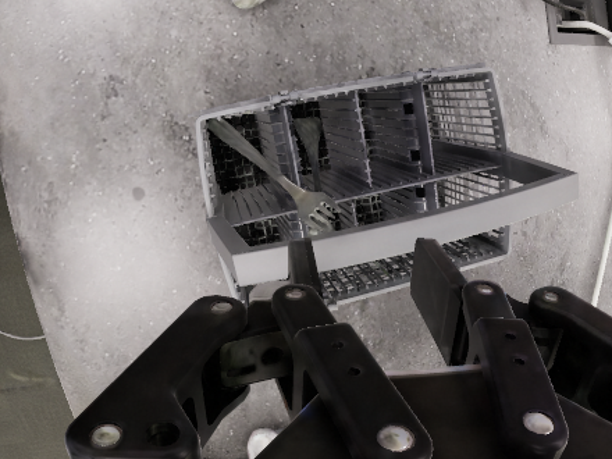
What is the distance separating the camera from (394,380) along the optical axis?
0.094 m

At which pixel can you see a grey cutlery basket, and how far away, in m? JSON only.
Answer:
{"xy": [399, 141], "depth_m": 0.379}

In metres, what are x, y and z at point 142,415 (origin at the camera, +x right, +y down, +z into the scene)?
(-0.028, 0.033, 0.079)

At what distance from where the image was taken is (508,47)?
1.497ft

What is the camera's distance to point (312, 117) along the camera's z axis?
0.428 m

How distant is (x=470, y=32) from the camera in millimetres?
444

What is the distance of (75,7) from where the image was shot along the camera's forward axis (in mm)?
364

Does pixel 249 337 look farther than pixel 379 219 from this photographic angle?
No

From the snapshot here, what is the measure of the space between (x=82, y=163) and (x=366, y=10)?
0.945ft

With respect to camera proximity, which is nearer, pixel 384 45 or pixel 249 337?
pixel 249 337

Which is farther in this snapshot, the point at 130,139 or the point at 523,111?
the point at 523,111

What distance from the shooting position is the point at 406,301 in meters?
0.500

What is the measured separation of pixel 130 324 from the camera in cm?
44.3

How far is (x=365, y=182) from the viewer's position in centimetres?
35.1

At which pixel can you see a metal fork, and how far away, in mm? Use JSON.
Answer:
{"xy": [305, 125], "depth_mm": 404}

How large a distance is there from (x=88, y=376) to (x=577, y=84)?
0.611 meters

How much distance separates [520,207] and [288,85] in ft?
0.796

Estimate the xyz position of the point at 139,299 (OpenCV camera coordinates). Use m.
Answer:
(-0.155, 0.065, 0.439)

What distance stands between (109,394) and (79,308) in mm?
390
